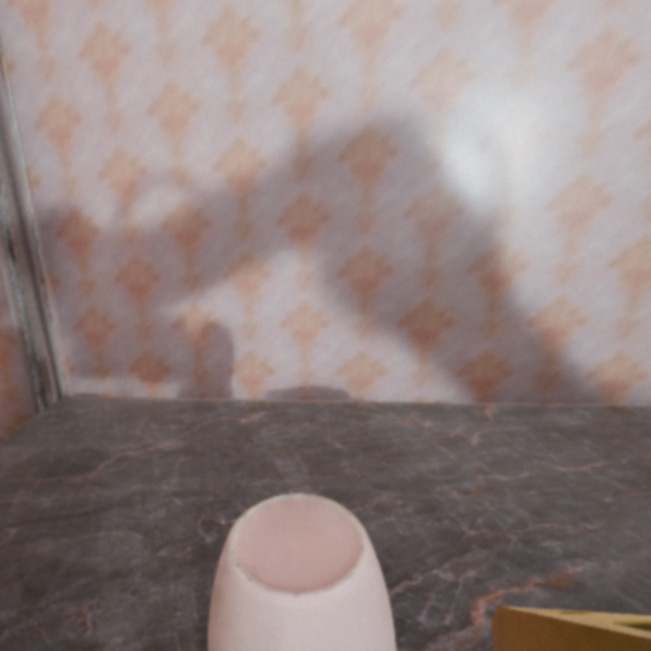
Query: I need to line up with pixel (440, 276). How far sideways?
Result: 19.4 centimetres to the right.
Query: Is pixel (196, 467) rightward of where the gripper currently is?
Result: No.
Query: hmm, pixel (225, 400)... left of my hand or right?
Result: Left.
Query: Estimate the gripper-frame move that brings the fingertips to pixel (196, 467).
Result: 6.8 centimetres to the left / 2.2 centimetres down / 30.8 centimetres forward.
